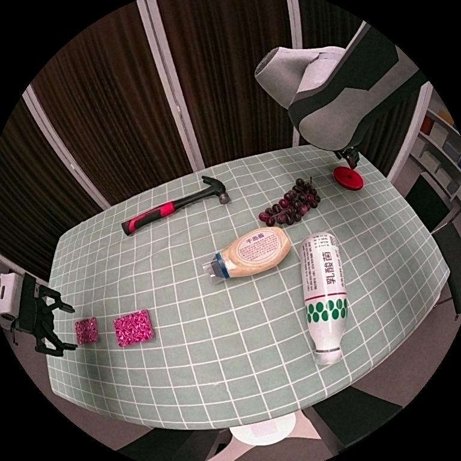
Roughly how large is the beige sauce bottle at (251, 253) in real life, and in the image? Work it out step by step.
Actual size ≈ 12.1 cm
Endpoints: (220, 267), (288, 238)
Apparent size = √((288 - 220)² + (267 - 238)²) = 74 px
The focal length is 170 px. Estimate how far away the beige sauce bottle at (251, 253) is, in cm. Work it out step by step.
Depth = focal length × actual size / apparent size = 170 × 12.1 / 74 = 27.8 cm
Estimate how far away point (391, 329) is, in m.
0.177
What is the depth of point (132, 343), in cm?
23.4
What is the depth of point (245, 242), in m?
0.283
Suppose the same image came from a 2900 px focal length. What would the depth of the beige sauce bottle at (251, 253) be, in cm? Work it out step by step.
Depth = focal length × actual size / apparent size = 2900 × 12.1 / 74 = 474.2 cm
